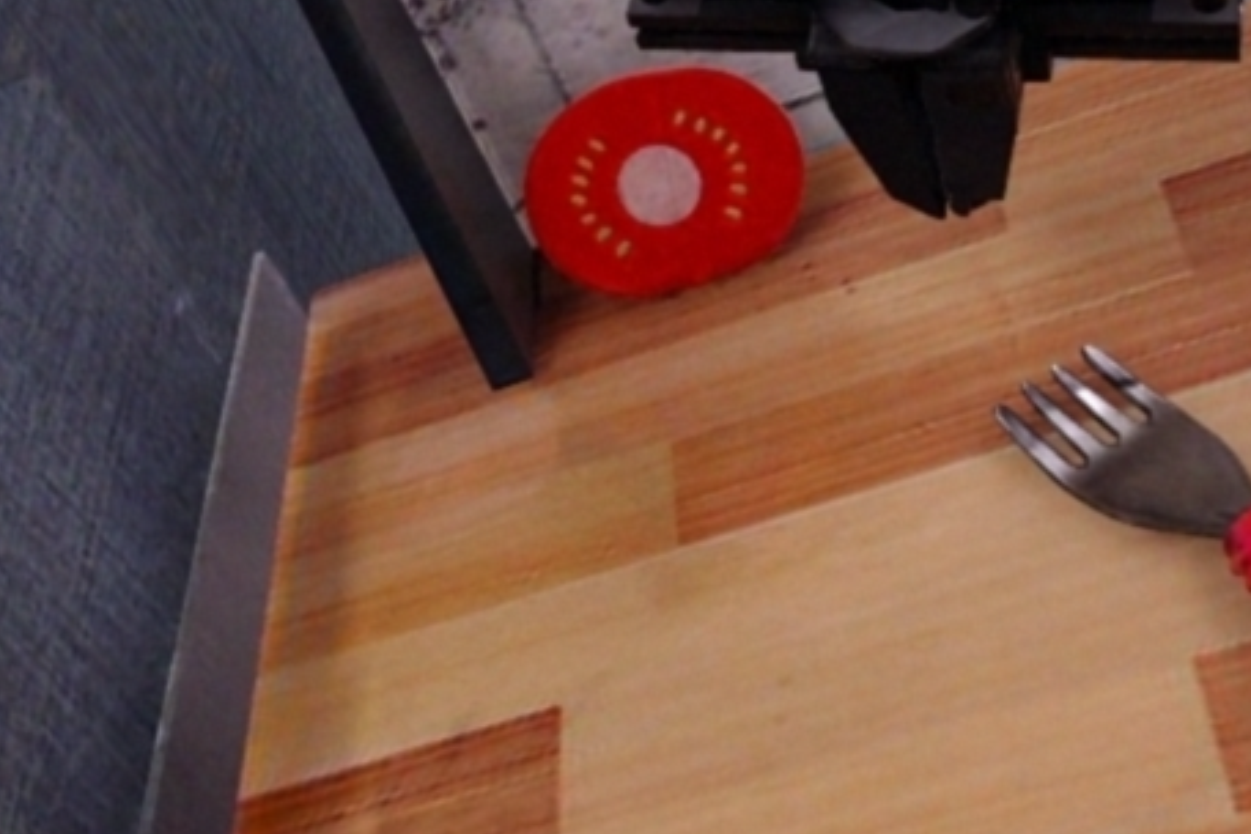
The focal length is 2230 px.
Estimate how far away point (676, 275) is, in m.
0.48
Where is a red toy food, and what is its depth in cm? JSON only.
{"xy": [698, 149], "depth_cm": 47.1}
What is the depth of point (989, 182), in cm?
38.6
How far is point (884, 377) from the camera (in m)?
0.44
